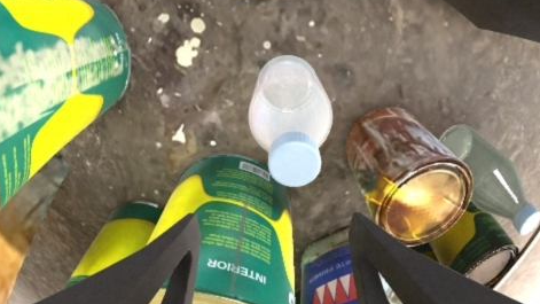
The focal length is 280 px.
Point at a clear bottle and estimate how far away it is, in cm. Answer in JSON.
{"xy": [306, 103], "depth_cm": 19.6}
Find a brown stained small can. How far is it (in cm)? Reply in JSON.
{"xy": [376, 150], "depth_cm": 27.0}
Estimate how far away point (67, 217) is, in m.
0.431
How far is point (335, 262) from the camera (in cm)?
35.1
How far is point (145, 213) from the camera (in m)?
0.374
